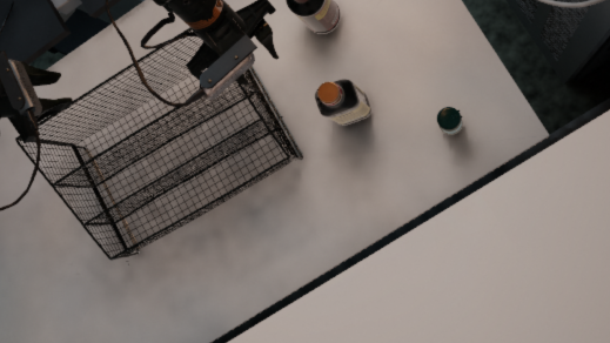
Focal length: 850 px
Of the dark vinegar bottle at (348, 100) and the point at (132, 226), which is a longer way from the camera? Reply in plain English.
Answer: It would be the point at (132, 226).
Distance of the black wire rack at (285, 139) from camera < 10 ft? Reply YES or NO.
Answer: YES
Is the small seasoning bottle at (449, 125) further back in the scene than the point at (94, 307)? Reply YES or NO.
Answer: NO
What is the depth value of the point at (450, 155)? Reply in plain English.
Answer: It's 4.7 ft away.
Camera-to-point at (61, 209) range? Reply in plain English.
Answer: Estimated at 5.2 ft.
